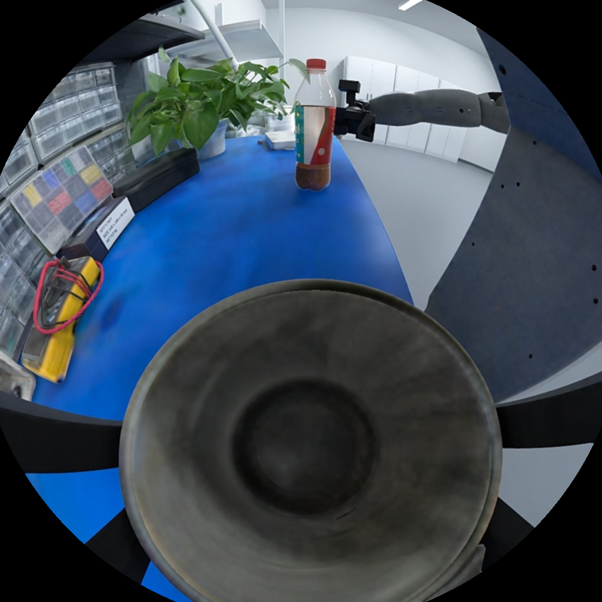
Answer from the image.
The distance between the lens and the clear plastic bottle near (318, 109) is 23 centimeters.
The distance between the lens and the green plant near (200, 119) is 33 centimeters.
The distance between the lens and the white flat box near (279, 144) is 52 centimeters.
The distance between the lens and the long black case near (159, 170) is 34 centimeters.
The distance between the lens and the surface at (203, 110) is 31 centimeters.
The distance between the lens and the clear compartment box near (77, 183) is 21 centimeters.
